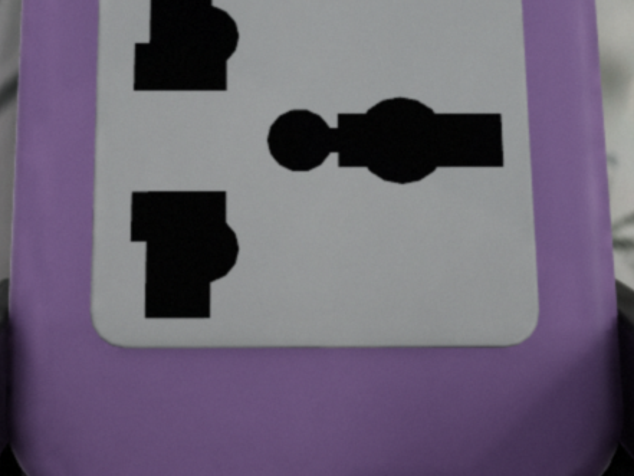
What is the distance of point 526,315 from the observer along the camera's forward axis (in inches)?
3.82

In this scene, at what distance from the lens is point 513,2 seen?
0.103 metres

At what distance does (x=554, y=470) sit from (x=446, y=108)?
0.029m

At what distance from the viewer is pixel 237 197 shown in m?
0.098

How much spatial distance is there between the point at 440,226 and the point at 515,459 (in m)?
0.019

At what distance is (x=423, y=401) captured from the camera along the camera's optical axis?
95 millimetres

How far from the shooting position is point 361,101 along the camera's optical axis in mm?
101

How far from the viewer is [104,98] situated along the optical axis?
0.326ft

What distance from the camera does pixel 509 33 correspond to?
4.04 inches

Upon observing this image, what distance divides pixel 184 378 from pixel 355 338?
1.3 cm

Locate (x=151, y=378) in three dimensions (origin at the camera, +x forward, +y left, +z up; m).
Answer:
(0.095, 0.013, -0.011)

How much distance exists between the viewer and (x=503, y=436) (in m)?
0.095

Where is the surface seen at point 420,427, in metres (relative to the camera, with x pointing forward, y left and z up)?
(0.095, -0.008, -0.014)
